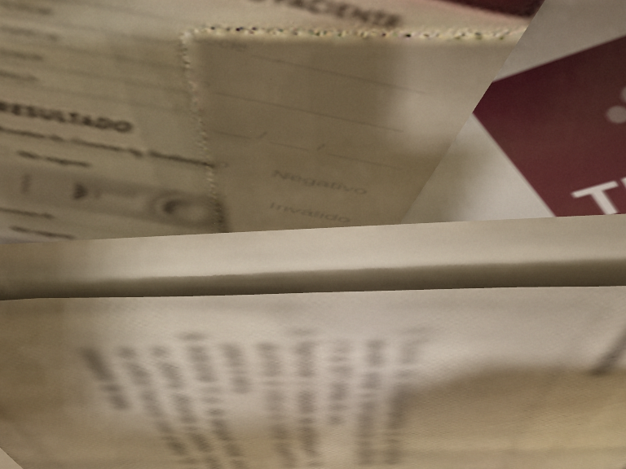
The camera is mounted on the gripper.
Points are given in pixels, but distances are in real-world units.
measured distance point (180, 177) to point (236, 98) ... 2.4 cm
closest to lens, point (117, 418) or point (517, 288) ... point (517, 288)
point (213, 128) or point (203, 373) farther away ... point (213, 128)
